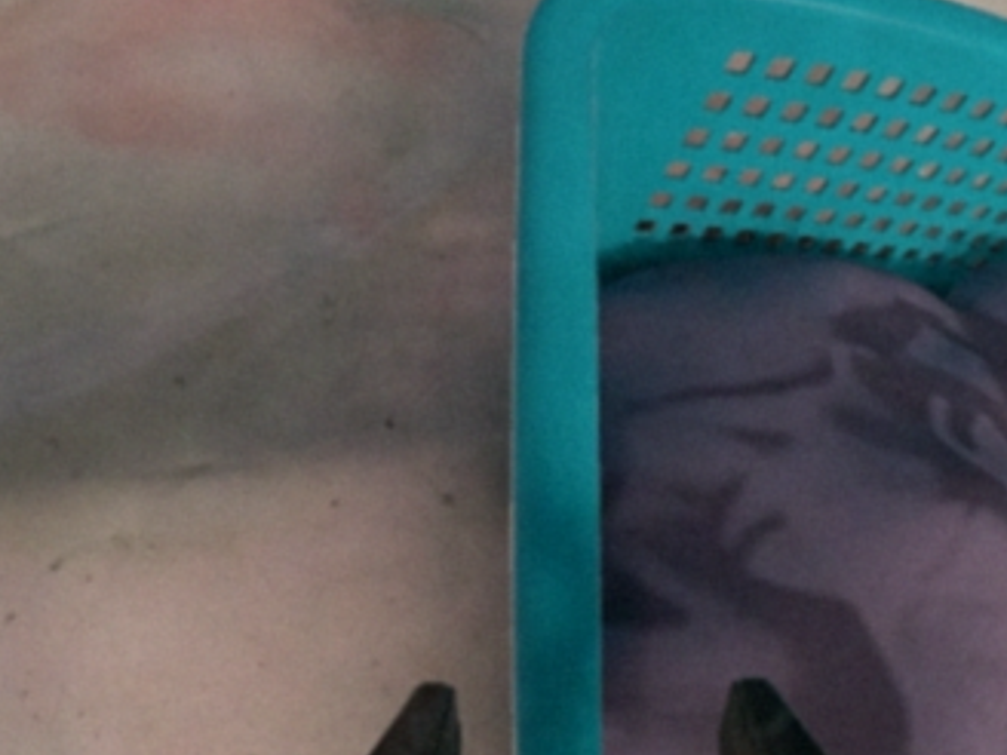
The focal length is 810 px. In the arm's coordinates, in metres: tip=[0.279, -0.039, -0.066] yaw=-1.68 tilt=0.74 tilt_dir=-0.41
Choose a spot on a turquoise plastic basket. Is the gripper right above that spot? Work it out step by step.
Turquoise plastic basket: at (606, 130)
Where the gripper would land: (563, 687)
Offset right in the picture ≈ 0.019 m
Offset up in the picture ≈ 0.113 m
Picture right, in the arm's axes = (cos(yaw), sin(yaw)) = (cos(-1.68), sin(-1.68)) = (-0.109, -0.994)
Picture up, in the arm's axes = (-sin(yaw), cos(yaw)) = (0.994, -0.109)
Move = offset right × picture right + offset up × picture up = 0.019 × (-0.109, -0.994) + 0.113 × (0.994, -0.109) = (0.110, -0.031) m
Goal = tip + move = (0.279, -0.039) + (0.110, -0.031) = (0.389, -0.070) m
Length of the move = √(0.110² + (-0.031)²) = 0.114 m
Lined up (within 0.02 m)? 0.114 ≥ 0.02, so no
